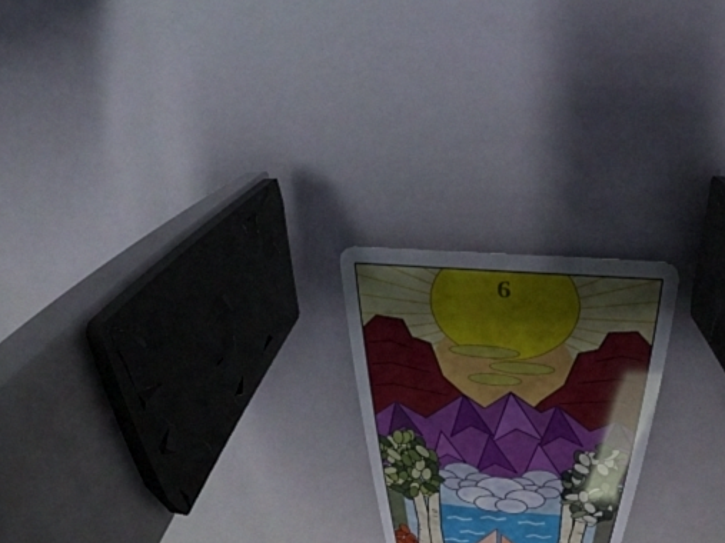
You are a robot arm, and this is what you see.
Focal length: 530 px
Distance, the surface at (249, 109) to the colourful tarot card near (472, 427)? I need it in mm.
The vector from the surface at (249, 109) to the colourful tarot card near (472, 427) has a length of 74 mm.
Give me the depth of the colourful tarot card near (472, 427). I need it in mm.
Along the camera's viewing axis, the colourful tarot card near (472, 427) is 101 mm out.
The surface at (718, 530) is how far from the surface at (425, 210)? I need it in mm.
distance from the surface at (425, 210) to the surface at (718, 530) is roughly 101 mm
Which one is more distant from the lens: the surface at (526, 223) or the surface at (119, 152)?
Between the surface at (526, 223) and the surface at (119, 152), the object deeper in the scene is the surface at (119, 152).
